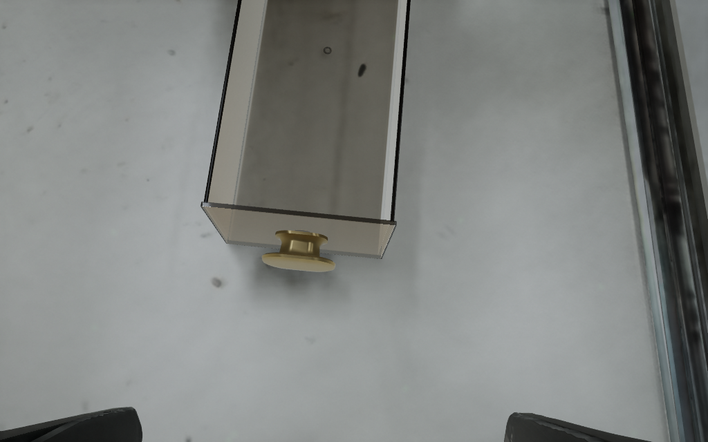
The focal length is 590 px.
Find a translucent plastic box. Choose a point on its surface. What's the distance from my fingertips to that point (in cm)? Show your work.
Where the fingertips would meet: at (322, 398), depth: about 13.9 cm
Translucent plastic box: at (301, 152), depth: about 29.7 cm
Ahead = object depth - fingertip depth = 29.7 - 13.9 = 15.8 cm
Right of the fingertips: about -1.9 cm
Down from the fingertips: about -7.7 cm
Total distance = sqrt(ahead^2 + right^2 + down^2) = sqrt(15.8^2 + (-1.9)^2 + (-7.7)^2) = 17.7 cm
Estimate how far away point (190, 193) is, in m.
0.290
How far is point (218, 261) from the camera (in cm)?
28.2
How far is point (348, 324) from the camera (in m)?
0.276
